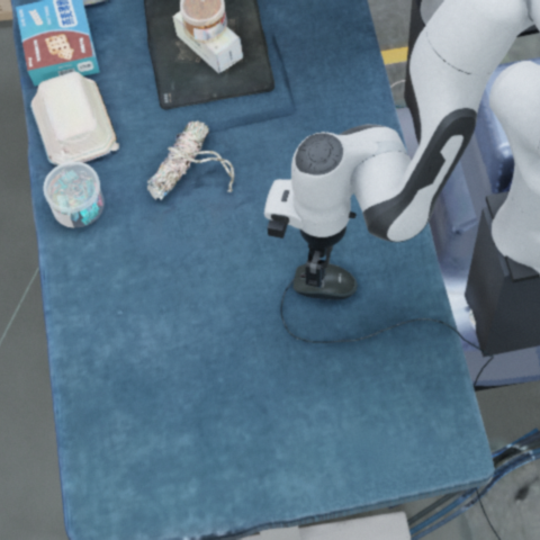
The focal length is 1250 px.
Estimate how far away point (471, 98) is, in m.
1.687
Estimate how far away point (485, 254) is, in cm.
229.0
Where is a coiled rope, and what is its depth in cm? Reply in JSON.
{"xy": [189, 145], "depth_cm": 230.1}
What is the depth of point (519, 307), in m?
2.307
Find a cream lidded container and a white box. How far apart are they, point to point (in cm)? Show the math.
Cream lidded container: pixel (73, 96), depth ≈ 233.5 cm
White box: pixel (224, 55), depth ≈ 237.4 cm
Offset in the image plane ≈ 29.3 cm
Depth offset = 237.4 - 233.5 = 3.9 cm
Total distance = sqrt(offset in the image plane^2 + depth offset^2) = sqrt(29.3^2 + 3.9^2) = 29.6 cm
